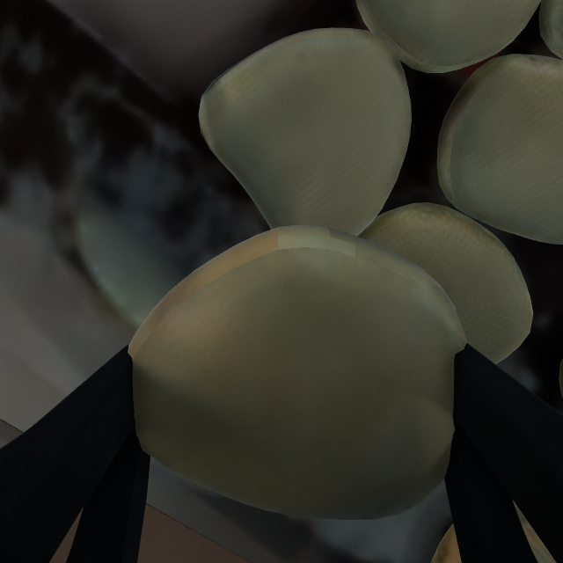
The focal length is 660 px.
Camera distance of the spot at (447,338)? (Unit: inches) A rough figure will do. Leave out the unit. 4
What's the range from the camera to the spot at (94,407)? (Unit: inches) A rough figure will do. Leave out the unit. 3
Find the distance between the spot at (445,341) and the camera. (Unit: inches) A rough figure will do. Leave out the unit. 4
